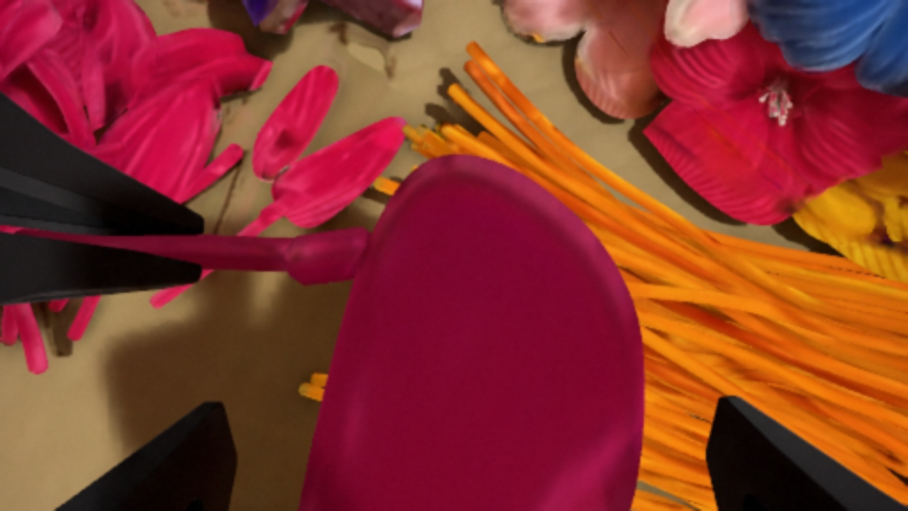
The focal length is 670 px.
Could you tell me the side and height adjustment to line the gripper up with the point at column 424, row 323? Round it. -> Left by 1 cm, up by 1 cm
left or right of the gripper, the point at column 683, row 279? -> Right
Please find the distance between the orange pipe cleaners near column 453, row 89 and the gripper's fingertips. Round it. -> 20 cm
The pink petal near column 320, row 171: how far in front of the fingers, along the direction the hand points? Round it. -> 22 cm
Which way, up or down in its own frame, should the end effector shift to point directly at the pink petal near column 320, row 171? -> Down
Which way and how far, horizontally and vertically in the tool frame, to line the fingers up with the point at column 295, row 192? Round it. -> Left by 8 cm, down by 6 cm
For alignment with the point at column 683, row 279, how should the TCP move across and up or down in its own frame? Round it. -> Right by 9 cm, down by 7 cm
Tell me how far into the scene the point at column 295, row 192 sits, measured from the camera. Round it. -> 32 cm
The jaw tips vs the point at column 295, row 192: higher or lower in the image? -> Lower
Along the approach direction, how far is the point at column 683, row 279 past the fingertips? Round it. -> 16 cm
